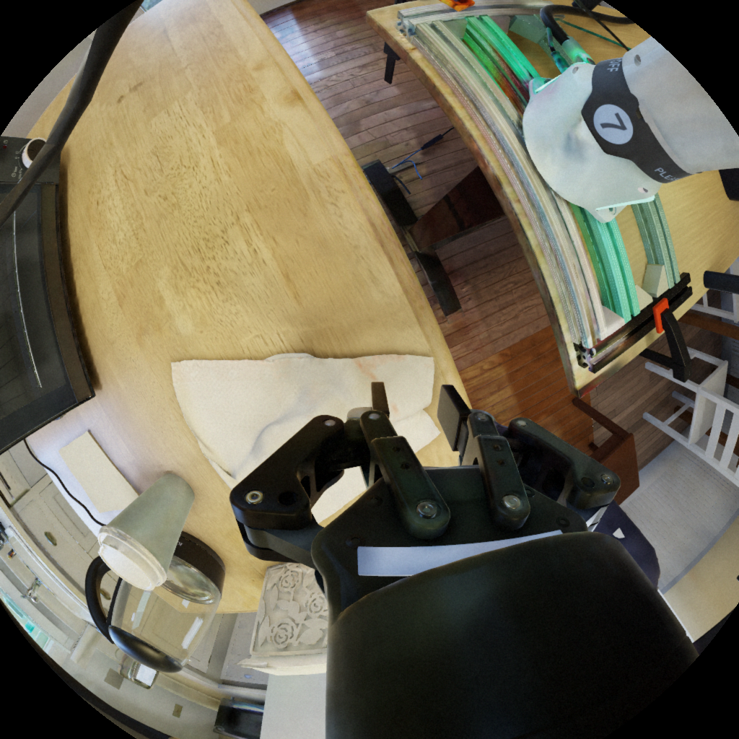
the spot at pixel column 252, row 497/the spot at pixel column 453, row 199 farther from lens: The spot at pixel column 453, row 199.
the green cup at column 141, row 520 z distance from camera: 22.7 centimetres.
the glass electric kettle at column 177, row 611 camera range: 24.2 centimetres.
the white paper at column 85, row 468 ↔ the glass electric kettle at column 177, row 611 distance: 27.9 centimetres.
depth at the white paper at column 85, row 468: 32.1 centimetres.
